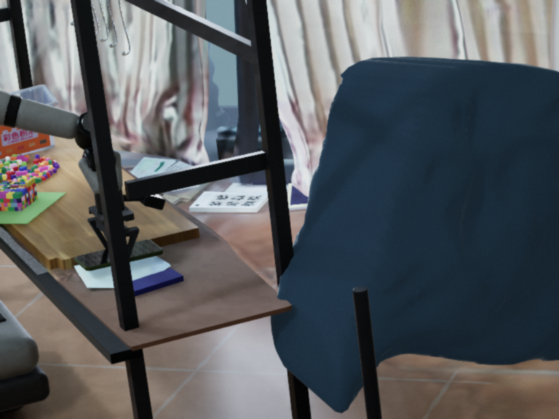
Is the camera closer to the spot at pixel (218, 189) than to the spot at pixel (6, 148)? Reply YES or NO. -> NO.
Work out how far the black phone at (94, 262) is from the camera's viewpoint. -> Around 14.6 ft.
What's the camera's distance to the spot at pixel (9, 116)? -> Around 14.5 ft.
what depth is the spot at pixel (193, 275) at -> Around 14.5 ft.
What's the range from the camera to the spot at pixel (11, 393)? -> Around 16.0 ft.
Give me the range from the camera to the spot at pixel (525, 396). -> Around 15.6 ft.
